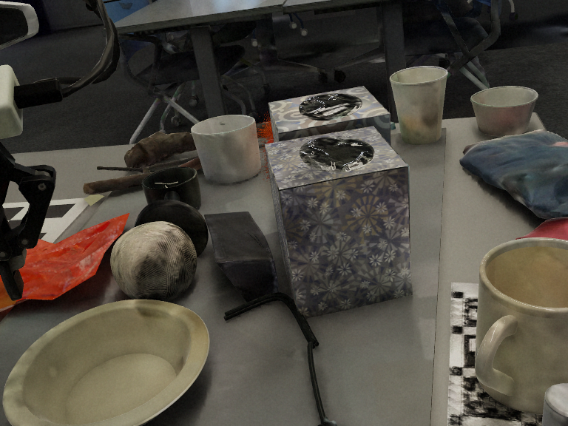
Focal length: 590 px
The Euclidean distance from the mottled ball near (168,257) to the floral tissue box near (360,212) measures 18.9 centimetres.
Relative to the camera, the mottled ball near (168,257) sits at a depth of 55.2 centimetres.
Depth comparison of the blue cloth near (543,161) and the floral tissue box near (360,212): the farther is the blue cloth.
